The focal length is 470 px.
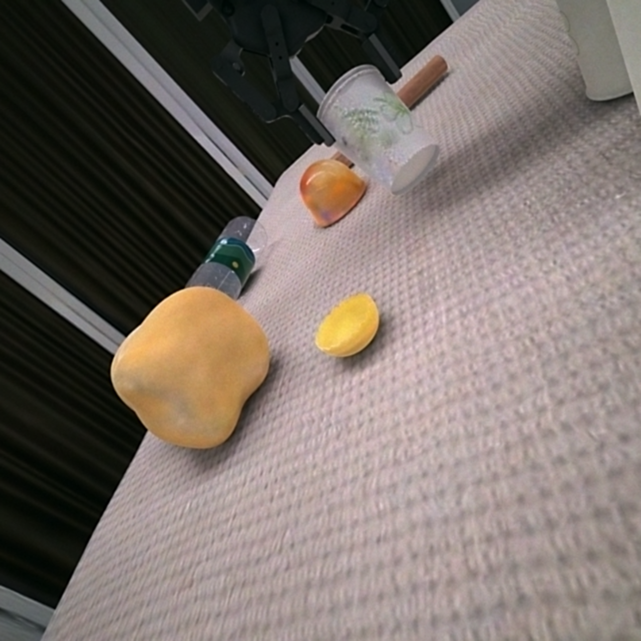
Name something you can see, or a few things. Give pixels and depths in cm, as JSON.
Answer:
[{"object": "white cups", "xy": [387, 151], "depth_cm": 36.0}, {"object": "brown wooden stick", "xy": [412, 95], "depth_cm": 64.2}, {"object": "clear plastic bottle", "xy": [237, 261], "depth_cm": 59.8}, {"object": "cup", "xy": [338, 81], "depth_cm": 36.7}, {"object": "yellow plush toy", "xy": [203, 331], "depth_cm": 33.4}, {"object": "small yellow bowl", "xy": [354, 323], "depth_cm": 32.9}]

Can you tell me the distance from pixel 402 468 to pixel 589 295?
115 millimetres

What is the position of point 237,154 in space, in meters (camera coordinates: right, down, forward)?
(-0.202, -0.405, 1.138)

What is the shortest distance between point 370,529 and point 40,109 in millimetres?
950

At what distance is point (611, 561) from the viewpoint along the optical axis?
5.40 inches

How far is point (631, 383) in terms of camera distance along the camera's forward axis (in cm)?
16.9

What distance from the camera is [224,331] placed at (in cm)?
34.0

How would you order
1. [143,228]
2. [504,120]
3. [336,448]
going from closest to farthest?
[336,448]
[504,120]
[143,228]

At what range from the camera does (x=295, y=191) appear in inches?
32.45

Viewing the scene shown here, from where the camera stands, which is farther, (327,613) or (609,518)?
(327,613)

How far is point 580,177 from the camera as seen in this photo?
0.27m

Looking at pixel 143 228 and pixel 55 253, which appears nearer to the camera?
pixel 55 253

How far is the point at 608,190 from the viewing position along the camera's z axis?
247mm

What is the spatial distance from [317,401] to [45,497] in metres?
0.56

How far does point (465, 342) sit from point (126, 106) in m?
0.97

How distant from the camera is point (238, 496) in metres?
0.30

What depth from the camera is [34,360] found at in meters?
0.78

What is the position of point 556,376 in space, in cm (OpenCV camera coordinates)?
(9.7, 2.3, 19.3)
